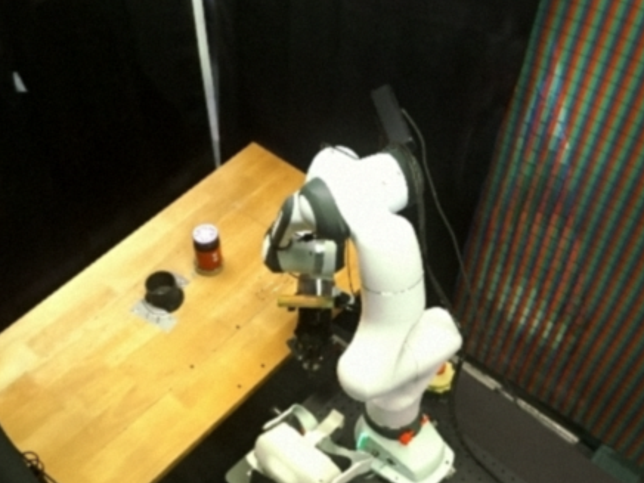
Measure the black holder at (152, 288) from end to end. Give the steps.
Real size: about 11.2 cm
Endpoints: (144, 281), (183, 300)
Apparent size = sqrt((183 - 144)^2 + (300 - 281)^2) = 43 px
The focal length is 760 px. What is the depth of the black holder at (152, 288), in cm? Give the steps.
Depth = focal length * real size / apparent size = 760 * 11.2 / 43 = 198.0 cm
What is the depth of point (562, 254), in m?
2.07
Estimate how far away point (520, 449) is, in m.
1.72
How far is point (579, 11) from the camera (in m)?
1.59
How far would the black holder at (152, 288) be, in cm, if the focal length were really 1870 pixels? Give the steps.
Depth = focal length * real size / apparent size = 1870 * 11.2 / 43 = 487.1 cm
